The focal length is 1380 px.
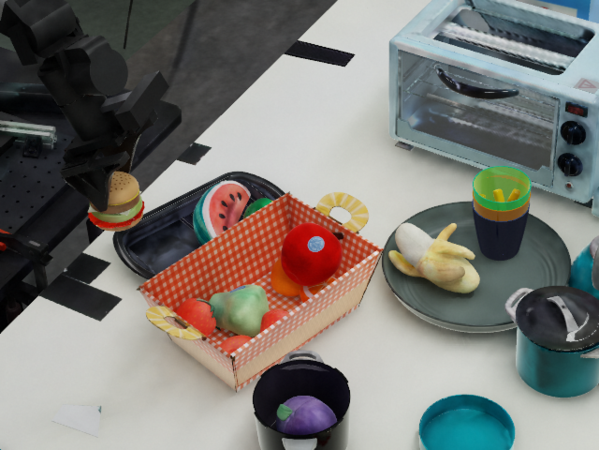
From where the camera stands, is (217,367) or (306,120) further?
(306,120)

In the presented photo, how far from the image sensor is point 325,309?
176.5 cm

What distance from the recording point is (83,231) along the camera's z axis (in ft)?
10.544

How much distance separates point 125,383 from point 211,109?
1880 mm

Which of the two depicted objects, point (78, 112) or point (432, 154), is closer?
point (78, 112)

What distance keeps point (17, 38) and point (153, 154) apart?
173.0 centimetres

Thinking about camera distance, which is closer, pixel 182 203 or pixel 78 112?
pixel 78 112

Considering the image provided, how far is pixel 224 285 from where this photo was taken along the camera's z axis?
1.841m

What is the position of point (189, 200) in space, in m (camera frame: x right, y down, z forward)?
(-0.158, -0.036, 1.995)

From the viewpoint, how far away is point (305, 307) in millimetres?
1710

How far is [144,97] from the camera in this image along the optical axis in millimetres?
1715

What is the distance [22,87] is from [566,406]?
991 mm

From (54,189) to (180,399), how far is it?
1.440 feet

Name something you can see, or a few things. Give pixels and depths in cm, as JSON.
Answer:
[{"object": "red toy apple", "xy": [299, 258], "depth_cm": 177.3}, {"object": "toy burger", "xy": [119, 206], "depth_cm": 182.4}, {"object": "dark pot lid", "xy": [537, 320], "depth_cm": 167.8}, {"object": "green cup", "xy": [485, 181], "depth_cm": 187.1}]

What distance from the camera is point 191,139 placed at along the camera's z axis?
136.66 inches

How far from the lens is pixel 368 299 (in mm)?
1854

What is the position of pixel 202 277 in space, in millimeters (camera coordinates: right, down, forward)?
(-127, 68, 1811)

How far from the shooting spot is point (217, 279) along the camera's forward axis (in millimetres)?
1830
